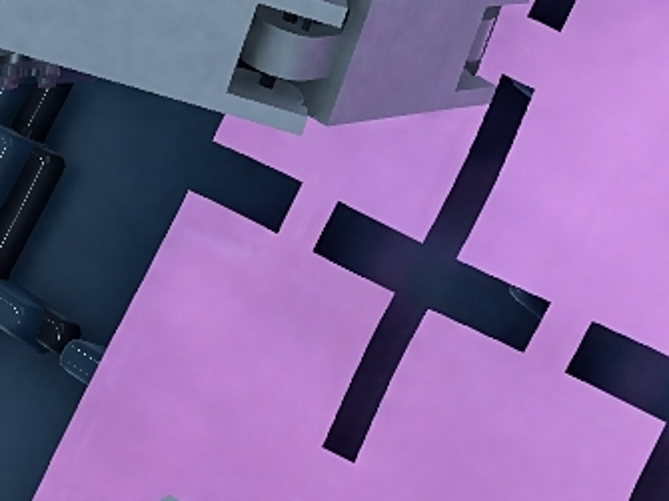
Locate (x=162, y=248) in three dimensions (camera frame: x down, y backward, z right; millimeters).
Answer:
(0, -898, -39)

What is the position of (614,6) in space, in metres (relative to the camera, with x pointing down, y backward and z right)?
(-0.052, -0.836, 0.059)

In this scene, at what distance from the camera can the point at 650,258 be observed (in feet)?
2.649

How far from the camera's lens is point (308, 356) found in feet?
2.817

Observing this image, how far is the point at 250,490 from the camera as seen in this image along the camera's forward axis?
857 mm

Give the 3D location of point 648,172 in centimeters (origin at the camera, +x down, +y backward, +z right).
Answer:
(-1.6, -81.5, 6.5)

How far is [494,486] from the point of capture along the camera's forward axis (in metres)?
0.814

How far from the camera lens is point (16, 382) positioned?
937 millimetres

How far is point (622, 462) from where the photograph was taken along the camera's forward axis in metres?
0.795

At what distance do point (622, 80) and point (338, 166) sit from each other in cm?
7.6

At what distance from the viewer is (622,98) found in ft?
2.710

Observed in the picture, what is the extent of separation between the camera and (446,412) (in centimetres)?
82.9

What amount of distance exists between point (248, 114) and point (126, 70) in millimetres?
24

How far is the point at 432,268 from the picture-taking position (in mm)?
864
